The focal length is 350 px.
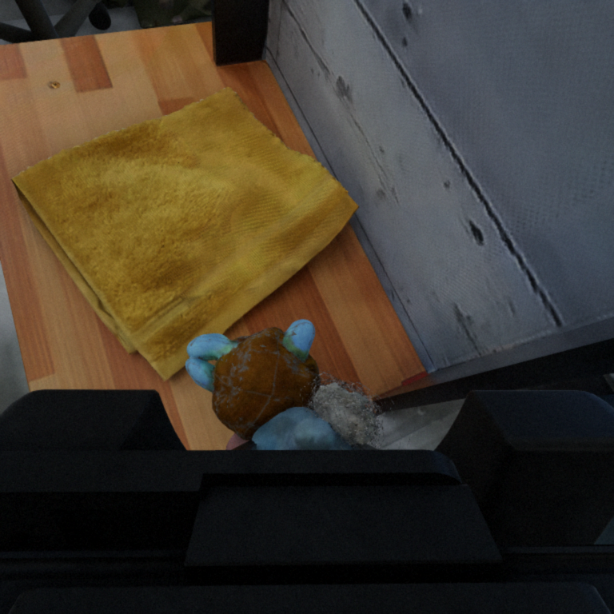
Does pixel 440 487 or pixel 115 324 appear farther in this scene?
pixel 115 324

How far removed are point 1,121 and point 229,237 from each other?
0.21 m

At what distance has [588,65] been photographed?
0.11 m

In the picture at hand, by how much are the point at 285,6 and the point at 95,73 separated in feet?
0.56

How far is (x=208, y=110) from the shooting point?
0.28 metres

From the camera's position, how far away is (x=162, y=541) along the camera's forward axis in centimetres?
4.4

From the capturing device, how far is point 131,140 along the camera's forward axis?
0.26m

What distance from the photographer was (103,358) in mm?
228

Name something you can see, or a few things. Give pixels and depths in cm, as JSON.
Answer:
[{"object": "yellow towel", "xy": [181, 249], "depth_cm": 23.3}]

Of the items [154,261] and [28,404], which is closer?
[28,404]

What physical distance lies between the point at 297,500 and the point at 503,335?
0.18 meters

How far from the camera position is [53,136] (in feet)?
0.91

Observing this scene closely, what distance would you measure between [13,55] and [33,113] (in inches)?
2.59

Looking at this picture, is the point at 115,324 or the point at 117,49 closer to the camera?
the point at 115,324

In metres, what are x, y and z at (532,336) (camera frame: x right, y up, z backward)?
(0.107, -0.014, -0.166)

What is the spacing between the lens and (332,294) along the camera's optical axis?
27.0cm

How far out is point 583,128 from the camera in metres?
0.12

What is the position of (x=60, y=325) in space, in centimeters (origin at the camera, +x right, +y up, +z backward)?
(-16.2, -1.2, -23.1)
